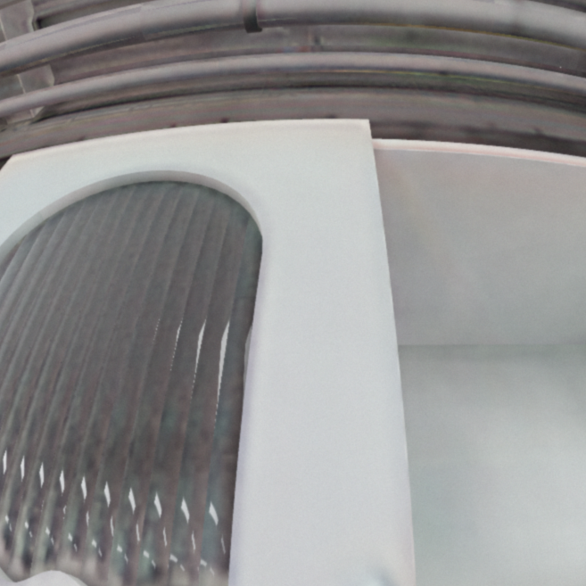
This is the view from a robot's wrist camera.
estimated depth of pixel (309, 222) (mm) ... 248
viewer distance to pixel (123, 98) (mm) ... 1201
estimated depth of pixel (179, 394) (mm) ... 192
pixel (191, 101) to pixel (144, 363) straight line (mm) ... 1081
depth at pixel (144, 363) (mm) ... 205
